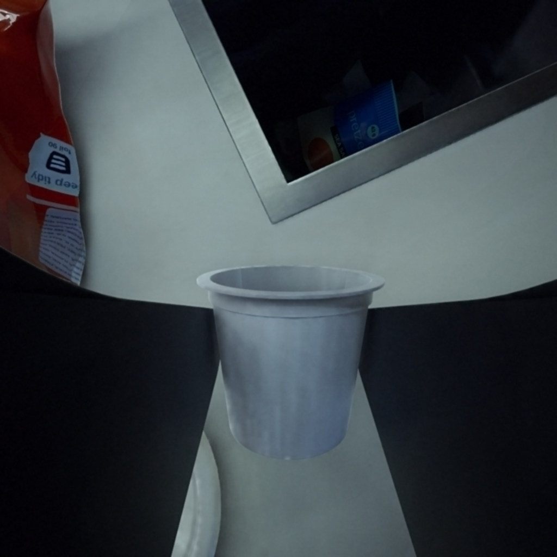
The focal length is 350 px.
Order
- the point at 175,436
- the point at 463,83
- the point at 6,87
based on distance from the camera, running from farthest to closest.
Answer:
the point at 463,83
the point at 6,87
the point at 175,436

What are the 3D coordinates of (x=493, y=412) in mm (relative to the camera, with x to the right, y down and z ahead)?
(25, 16, 41)

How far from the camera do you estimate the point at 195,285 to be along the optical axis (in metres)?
0.19

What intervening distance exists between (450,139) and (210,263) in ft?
0.49

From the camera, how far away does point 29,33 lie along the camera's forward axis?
15.2 cm

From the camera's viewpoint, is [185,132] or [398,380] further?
[185,132]

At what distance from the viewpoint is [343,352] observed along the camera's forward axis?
81 millimetres

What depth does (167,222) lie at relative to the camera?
189 millimetres

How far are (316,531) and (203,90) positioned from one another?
246 millimetres

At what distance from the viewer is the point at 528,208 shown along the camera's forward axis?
0.19 meters

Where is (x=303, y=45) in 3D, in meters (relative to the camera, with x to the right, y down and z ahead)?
(0.040, -0.369, 0.548)

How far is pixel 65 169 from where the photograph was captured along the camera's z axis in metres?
0.17

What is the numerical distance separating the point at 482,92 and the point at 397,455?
0.54m

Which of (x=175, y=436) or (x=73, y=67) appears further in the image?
(x=73, y=67)

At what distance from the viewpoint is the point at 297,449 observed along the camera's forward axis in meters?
0.09

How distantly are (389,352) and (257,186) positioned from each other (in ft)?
0.45

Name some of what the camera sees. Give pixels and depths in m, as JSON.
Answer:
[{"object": "small plastic cup", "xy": [271, 351], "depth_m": 0.078}]

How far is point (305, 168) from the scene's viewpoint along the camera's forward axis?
53.8cm
